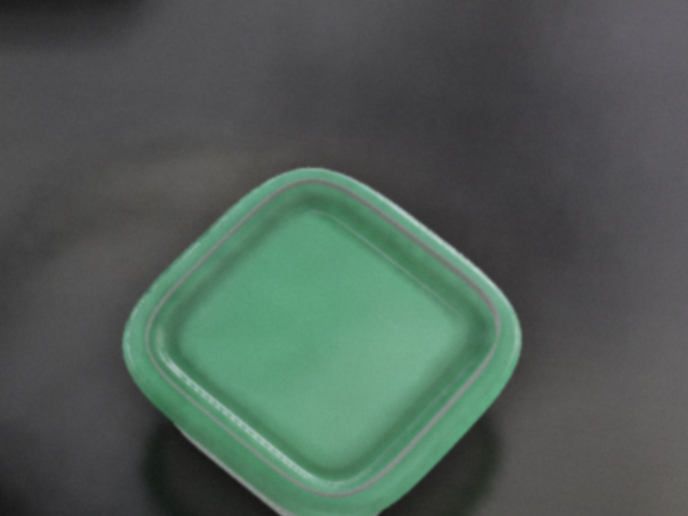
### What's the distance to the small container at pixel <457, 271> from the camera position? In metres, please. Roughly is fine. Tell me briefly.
Its depth is about 0.64 meters.

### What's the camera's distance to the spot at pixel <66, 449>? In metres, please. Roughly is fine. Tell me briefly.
The depth is 0.65 meters.

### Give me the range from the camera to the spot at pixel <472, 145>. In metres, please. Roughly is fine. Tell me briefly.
The spot at pixel <472, 145> sits about 0.71 meters away.

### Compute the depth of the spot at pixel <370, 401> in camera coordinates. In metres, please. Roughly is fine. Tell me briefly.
Close to 0.62 meters.

